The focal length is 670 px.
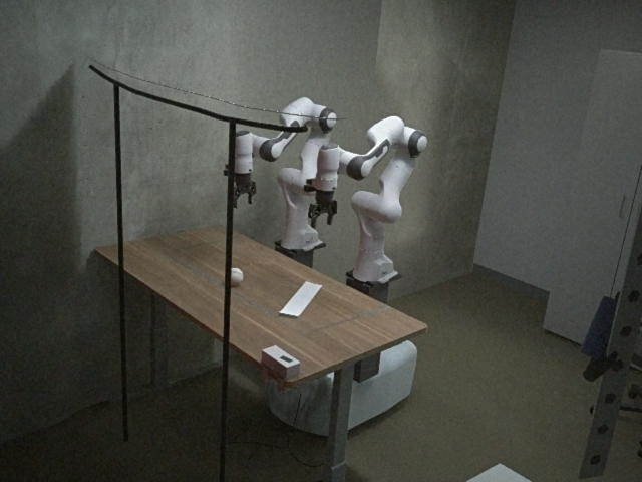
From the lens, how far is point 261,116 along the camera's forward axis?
362.8 cm

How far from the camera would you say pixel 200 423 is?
132.53 inches

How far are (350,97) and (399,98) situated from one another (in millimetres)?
457

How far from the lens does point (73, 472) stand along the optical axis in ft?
9.707

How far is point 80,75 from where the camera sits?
2.896 m

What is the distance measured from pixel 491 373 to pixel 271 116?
201.8 cm

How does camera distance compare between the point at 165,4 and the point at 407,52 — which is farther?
the point at 407,52

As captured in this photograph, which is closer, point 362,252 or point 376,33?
point 362,252

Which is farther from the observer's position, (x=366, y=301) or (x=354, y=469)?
(x=354, y=469)

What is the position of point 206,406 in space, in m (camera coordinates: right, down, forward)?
(-0.605, 0.870, 3.510)

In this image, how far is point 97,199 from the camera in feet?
10.248

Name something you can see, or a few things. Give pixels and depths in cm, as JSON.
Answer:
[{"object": "white power outlet box", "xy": [292, 368], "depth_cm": 219.0}, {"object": "white paper strip", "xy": [302, 299], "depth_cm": 278.4}]

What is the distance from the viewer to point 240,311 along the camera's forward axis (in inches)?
103.86

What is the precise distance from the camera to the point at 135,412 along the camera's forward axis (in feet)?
11.201

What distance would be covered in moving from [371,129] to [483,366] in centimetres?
198.7

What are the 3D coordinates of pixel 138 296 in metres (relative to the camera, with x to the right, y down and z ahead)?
(-0.941, 0.288, 3.441)

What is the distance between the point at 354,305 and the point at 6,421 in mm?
1728

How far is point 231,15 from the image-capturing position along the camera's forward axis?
3.312 m
